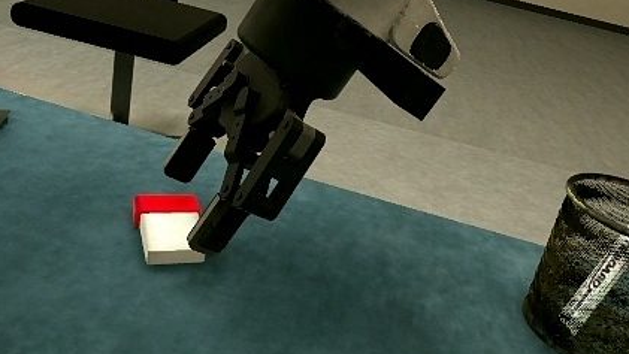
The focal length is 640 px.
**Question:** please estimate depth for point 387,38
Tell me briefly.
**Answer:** Depth: 375 mm.

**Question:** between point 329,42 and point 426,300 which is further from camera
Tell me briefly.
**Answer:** Point 426,300 is further away.

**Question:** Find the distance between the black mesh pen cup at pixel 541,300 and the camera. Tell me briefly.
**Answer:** Roughly 419 mm.

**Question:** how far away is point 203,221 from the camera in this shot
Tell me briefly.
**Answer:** 379 mm from the camera.

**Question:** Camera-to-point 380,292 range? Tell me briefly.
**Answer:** Around 430 mm.

